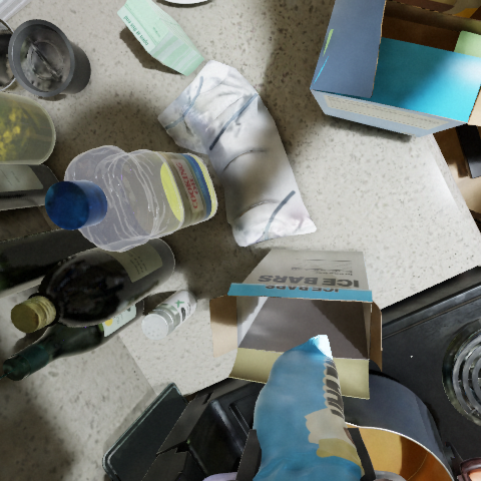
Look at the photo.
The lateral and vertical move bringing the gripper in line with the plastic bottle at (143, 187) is 16 cm to the left and 14 cm up.
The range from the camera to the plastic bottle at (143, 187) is 37 cm.
